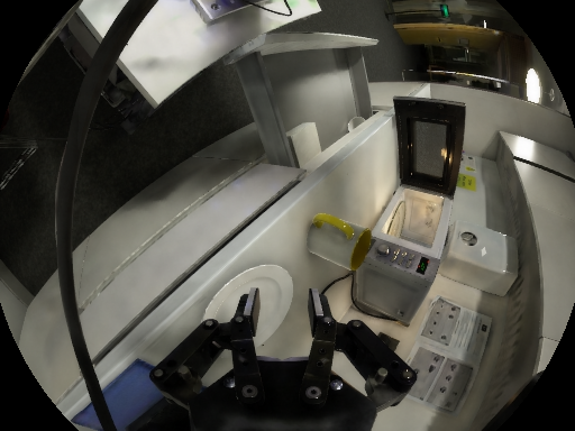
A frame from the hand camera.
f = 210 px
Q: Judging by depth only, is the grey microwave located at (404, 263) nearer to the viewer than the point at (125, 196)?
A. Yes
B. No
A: A. Yes
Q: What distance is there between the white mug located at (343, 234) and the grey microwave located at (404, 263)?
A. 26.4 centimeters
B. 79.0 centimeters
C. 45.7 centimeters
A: A. 26.4 centimeters
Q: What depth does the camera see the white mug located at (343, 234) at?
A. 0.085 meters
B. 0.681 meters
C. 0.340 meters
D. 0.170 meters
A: C. 0.340 meters
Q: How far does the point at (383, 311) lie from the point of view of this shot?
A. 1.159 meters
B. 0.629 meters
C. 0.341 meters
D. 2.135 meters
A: B. 0.629 meters
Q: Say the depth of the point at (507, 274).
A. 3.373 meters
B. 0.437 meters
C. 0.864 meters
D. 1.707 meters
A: B. 0.437 meters
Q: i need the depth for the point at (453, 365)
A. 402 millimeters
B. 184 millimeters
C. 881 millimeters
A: A. 402 millimeters
